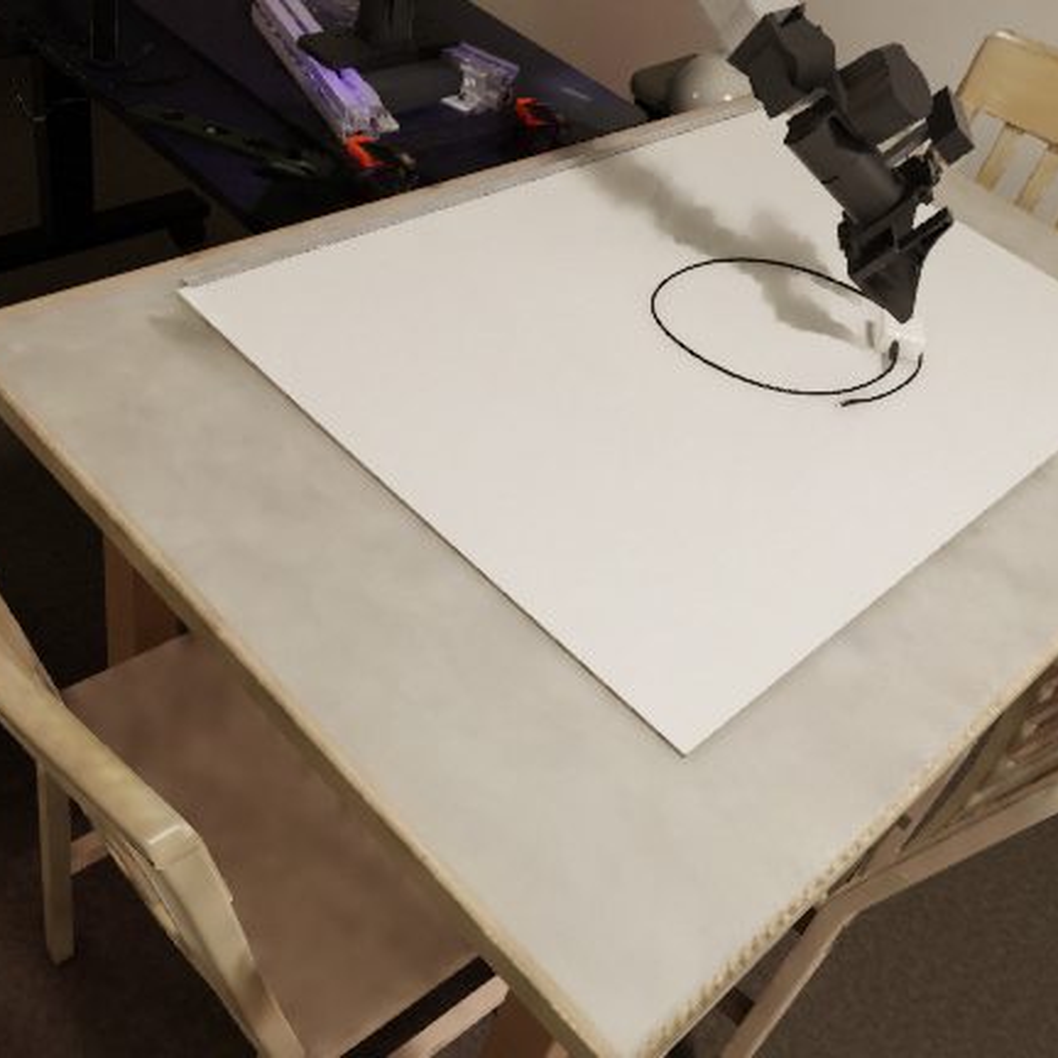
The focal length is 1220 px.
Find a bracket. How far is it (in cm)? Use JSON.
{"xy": [197, 126], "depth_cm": 130.3}
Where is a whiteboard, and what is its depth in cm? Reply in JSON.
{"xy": [442, 324], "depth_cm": 110.0}
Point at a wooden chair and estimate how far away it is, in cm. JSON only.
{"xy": [180, 755], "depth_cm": 109.1}
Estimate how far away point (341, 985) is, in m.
0.975
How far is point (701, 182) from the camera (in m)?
1.396
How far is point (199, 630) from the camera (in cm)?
83.1
